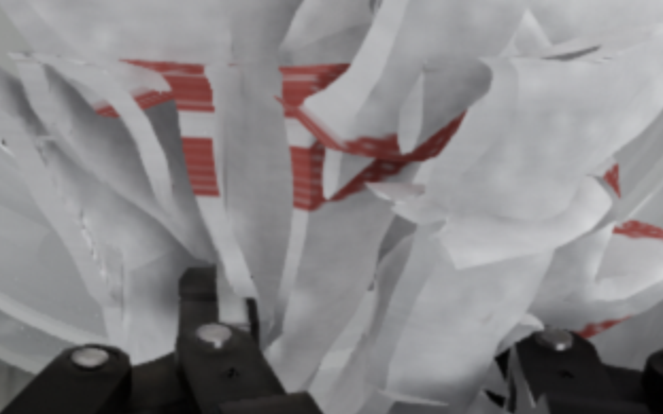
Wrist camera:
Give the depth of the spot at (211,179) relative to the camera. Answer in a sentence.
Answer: The spot at (211,179) sits about 13.0 cm away.
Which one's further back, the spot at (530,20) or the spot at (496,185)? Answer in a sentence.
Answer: That would be the spot at (530,20).
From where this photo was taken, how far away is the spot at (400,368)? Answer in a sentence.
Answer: Its depth is about 11.7 cm.
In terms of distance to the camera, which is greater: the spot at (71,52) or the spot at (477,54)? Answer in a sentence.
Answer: The spot at (71,52) is further away.
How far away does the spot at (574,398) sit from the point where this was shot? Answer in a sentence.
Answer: It's roughly 11.0 cm from the lens.
